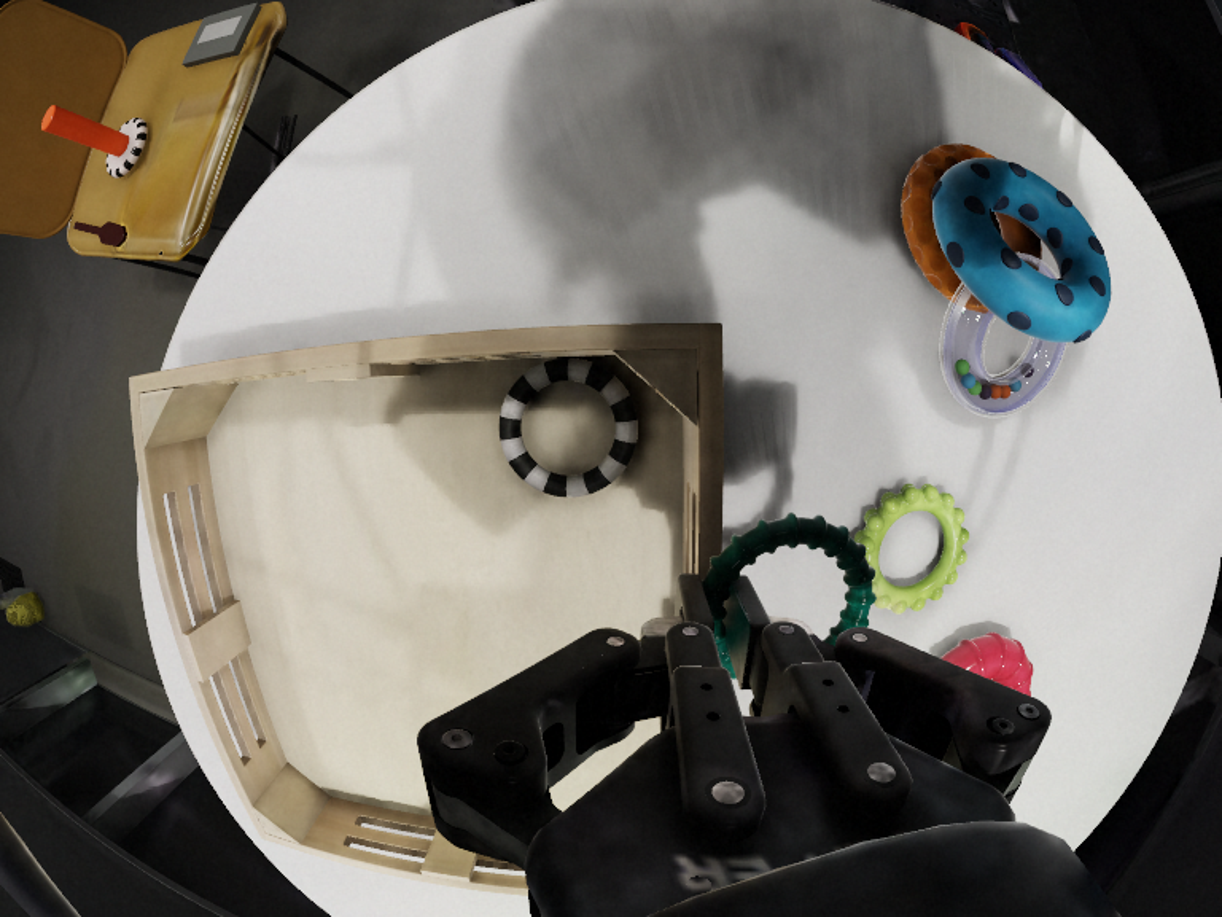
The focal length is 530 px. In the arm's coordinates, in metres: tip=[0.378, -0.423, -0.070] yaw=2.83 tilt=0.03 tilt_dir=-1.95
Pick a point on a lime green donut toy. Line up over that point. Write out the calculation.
Lime green donut toy: at (952, 543)
Going straight down, the gripper lands at: (701, 576)
Offset right in the image: about 0.140 m
Offset up in the image: about -0.001 m
Image right, in the arm's axes = (cos(yaw), sin(yaw)) = (cos(2.83), sin(2.83)) = (-0.952, 0.307)
Image up, in the arm's axes = (-sin(yaw), cos(yaw)) = (-0.307, -0.952)
Move = offset right * image right + offset up * image up = 0.140 * (-0.952, 0.307) + (-0.001) * (-0.307, -0.952) = (-0.133, 0.044) m
New position = tip + move = (0.378, -0.423) + (-0.133, 0.044) = (0.245, -0.379) m
Length of the move = sqrt((-0.133)^2 + 0.044^2) = 0.140 m
Lined up to begin with (within 0.02 m)? 0.140 >= 0.02, so no
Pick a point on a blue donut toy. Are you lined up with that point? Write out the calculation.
Blue donut toy: at (1084, 284)
Going straight down, the gripper lands at: (701, 576)
Offset right in the image: about 0.157 m
Offset up in the image: about 0.126 m
Image right, in the arm's axes = (cos(yaw), sin(yaw)) = (cos(2.83), sin(2.83)) = (-0.952, 0.307)
Image up, in the arm's axes = (-sin(yaw), cos(yaw)) = (-0.307, -0.952)
Move = offset right * image right + offset up * image up = 0.157 * (-0.952, 0.307) + 0.126 * (-0.307, -0.952) = (-0.188, -0.072) m
New position = tip + move = (0.378, -0.423) + (-0.188, -0.072) = (0.190, -0.495) m
Length of the move = sqrt((-0.188)^2 + (-0.072)^2) = 0.201 m
Lined up (within 0.02 m)? 0.201 >= 0.02, so no
